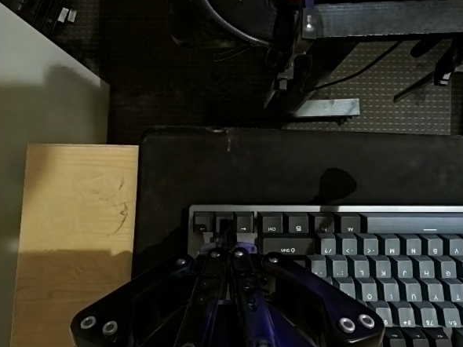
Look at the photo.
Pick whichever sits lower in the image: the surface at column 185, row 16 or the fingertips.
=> The fingertips
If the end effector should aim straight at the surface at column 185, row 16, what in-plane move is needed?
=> Left by 55 millimetres, up by 192 millimetres
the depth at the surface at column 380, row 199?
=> ~247 millimetres
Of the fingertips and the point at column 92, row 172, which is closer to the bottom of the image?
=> The fingertips
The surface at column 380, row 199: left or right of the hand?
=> Right
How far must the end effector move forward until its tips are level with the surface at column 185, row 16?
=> ~178 millimetres
